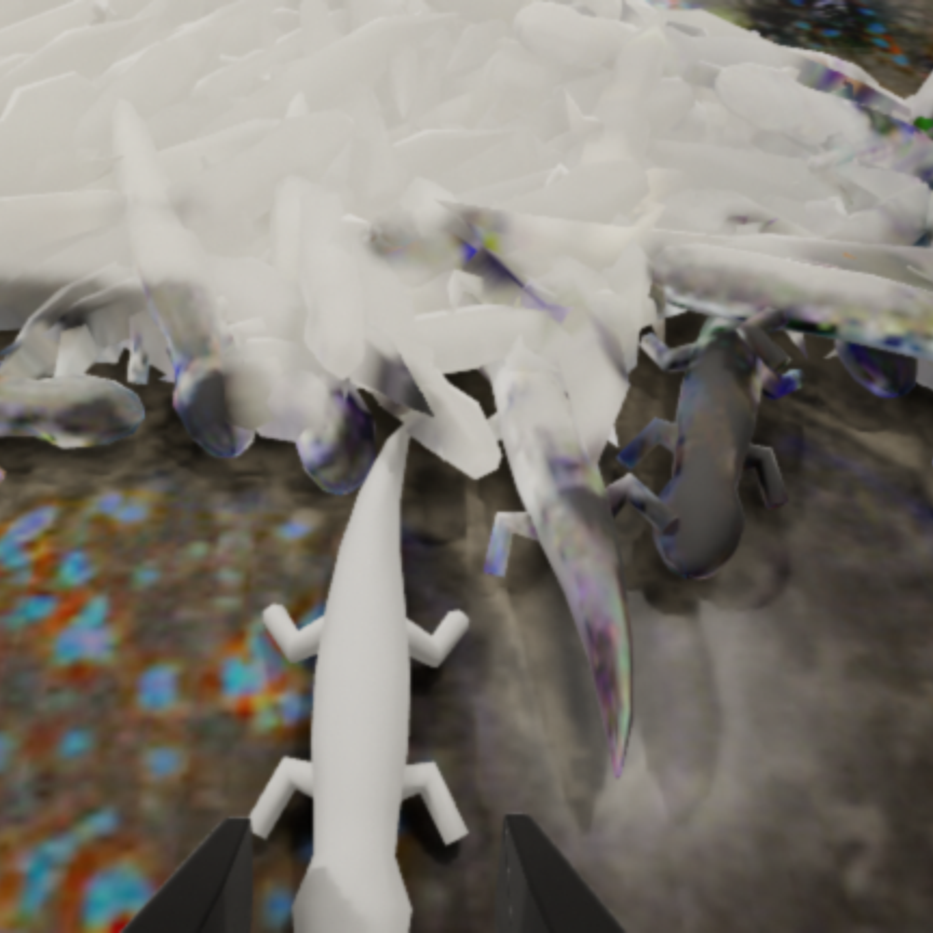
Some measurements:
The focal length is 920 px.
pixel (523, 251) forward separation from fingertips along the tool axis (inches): 3.6
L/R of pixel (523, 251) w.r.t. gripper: right
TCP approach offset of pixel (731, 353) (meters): 0.078
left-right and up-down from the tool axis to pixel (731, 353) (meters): right: 0.061 and up: 0.040
